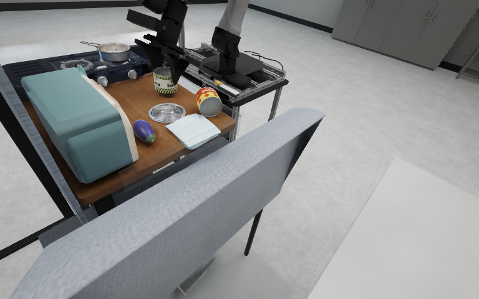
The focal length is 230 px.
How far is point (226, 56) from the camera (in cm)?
80.0
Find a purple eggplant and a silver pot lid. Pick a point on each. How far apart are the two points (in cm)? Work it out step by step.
Purple eggplant: pixel (145, 129), depth ≈ 52.0 cm
Silver pot lid: pixel (172, 111), depth ≈ 64.4 cm
Gap in the image plane ≈ 6.7 cm
Depth gap = 64.4 − 52.0 = 12.4 cm
Straight-line distance = √(gap in the image plane² + depth gap²) = √(6.7² + 12.4²) = 14.1 cm
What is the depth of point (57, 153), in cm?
48.0
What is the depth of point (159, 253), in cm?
39.7
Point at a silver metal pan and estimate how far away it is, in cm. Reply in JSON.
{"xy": [120, 53], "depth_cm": 72.2}
